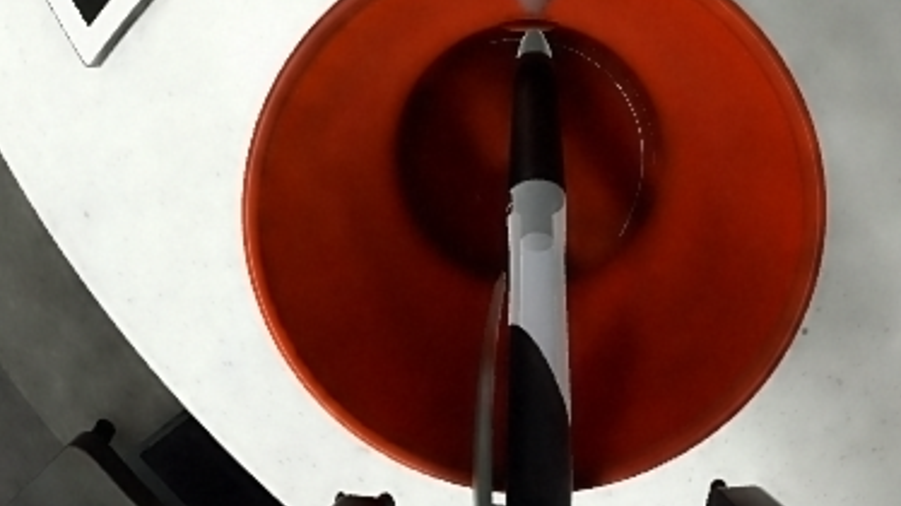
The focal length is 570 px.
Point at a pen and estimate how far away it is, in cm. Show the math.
Pixel: (538, 333)
Edges: (474, 416), (570, 416)
Span in pixels = 570 - 474 = 96 px
Real span: about 1.4 cm
Depth = focal length * real span / span in pixels = 570 * 1.4 / 96 = 8.3 cm
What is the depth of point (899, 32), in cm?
15.7
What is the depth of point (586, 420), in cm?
9.8
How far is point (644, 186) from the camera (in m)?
0.161
